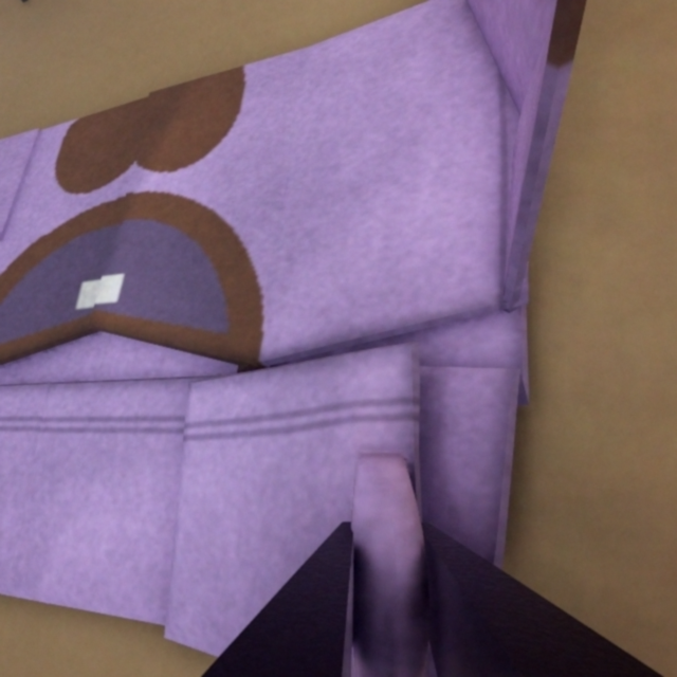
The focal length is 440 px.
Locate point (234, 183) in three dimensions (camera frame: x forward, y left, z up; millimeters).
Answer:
(179, 42, 62)

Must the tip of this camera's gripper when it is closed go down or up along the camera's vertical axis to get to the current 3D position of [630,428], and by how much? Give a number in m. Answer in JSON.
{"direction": "up", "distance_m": 0.018}

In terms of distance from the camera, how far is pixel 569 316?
0.417 feet

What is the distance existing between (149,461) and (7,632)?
85 millimetres

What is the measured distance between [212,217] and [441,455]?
0.419 feet

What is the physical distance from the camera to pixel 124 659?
0.140 m

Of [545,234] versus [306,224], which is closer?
[545,234]

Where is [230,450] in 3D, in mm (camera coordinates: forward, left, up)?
(129, 32, -32)

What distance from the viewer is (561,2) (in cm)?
6.4

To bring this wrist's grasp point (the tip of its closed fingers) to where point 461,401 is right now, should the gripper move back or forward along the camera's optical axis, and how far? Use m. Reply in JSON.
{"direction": "forward", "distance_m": 0.023}

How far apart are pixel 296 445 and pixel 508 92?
126 millimetres

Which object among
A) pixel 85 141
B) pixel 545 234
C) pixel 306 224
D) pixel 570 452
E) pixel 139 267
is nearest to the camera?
pixel 570 452

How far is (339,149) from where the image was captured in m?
0.163

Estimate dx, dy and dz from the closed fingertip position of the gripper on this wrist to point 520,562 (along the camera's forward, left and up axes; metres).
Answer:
(0.023, -0.037, -0.016)

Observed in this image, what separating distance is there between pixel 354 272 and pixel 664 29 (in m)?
0.129

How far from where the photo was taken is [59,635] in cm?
15.1

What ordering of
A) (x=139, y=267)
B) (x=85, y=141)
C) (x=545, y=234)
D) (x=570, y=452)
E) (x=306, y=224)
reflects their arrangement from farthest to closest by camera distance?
(x=85, y=141)
(x=139, y=267)
(x=306, y=224)
(x=545, y=234)
(x=570, y=452)

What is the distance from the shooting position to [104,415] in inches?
6.35

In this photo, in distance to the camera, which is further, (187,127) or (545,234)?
(187,127)

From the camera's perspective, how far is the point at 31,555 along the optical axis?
155 mm

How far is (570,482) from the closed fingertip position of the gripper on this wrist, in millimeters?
56

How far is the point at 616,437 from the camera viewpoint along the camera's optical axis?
11.4cm

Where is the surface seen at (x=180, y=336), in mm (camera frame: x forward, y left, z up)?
(162, 58, 1)

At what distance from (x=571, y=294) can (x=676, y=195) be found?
41 mm

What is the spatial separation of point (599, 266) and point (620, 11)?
0.098m

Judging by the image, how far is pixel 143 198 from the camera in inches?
7.70

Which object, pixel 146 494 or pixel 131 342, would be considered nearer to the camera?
pixel 146 494
